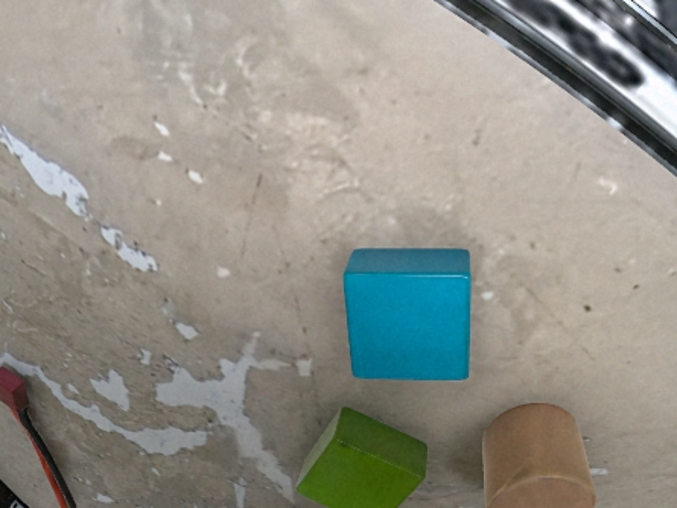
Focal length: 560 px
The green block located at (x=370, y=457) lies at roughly 14.9 cm from the camera.
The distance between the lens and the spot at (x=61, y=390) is 18.6 cm.
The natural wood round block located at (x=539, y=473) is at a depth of 12.5 cm.
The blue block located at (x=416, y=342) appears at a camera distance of 13.1 cm.
